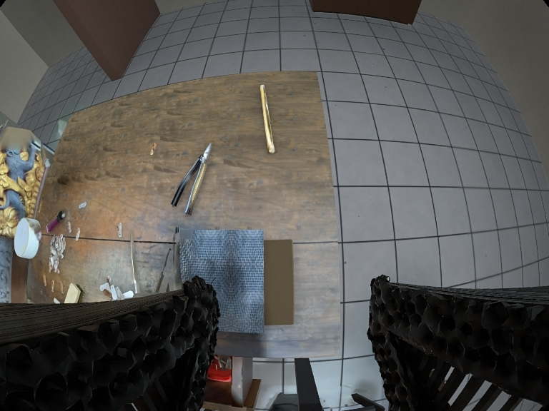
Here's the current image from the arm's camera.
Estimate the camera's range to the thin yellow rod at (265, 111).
Around 41.5 centimetres.
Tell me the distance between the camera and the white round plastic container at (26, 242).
33.0 centimetres or so.
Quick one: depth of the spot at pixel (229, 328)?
Roughly 28.4 centimetres from the viewpoint.
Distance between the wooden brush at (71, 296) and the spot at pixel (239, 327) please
approx 35.3 centimetres
